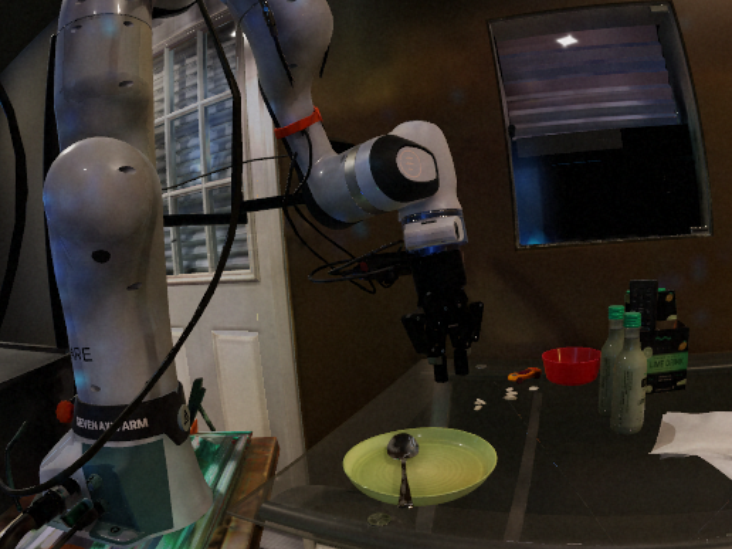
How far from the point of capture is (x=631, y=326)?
53.1 cm

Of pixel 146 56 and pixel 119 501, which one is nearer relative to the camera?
pixel 119 501

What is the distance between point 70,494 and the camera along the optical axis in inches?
13.81

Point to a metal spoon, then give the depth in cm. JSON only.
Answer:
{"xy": [407, 443], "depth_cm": 58.3}

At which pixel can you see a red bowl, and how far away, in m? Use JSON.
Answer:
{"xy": [559, 372], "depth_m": 0.766}

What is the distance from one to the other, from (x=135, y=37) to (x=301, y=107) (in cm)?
25.0

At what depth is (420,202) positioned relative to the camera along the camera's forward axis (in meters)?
0.584

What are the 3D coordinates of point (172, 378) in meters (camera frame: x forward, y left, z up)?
(0.425, 0.195, -0.106)

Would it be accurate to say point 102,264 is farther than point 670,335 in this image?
No

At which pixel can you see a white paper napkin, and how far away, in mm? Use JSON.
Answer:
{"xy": [719, 446], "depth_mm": 418}

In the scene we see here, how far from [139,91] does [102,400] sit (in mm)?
308

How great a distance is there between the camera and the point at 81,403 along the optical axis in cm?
37.5

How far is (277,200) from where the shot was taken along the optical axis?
0.947 meters

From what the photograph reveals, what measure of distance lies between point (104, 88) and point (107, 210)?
5.98 inches

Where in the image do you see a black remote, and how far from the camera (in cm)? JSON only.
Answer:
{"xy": [640, 298], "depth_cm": 66.8}

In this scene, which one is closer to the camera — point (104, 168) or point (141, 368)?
point (104, 168)

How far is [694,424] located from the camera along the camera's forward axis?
0.503 meters

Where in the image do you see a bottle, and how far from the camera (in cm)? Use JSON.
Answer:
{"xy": [636, 368], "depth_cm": 52.2}

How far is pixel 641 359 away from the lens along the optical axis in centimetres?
52.5

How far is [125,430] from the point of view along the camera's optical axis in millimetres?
371

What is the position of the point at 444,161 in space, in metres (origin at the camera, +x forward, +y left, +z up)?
(0.599, -0.108, 0.153)

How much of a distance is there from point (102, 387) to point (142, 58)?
0.330 m
